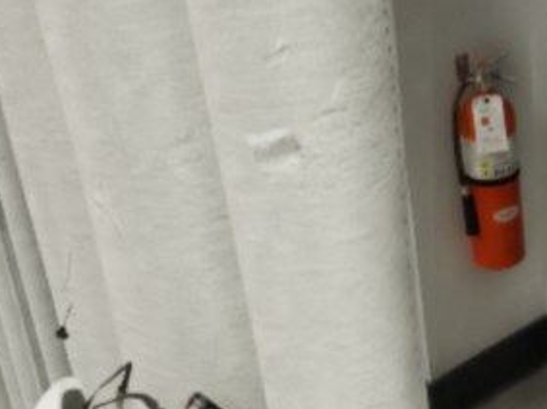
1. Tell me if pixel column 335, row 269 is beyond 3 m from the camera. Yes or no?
no
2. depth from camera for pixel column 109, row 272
1.34 m
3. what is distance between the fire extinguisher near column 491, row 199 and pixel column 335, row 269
2.09 m
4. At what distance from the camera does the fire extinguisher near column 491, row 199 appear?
3.15 m
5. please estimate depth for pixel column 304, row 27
1.04 m
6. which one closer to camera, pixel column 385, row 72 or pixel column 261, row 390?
pixel column 385, row 72
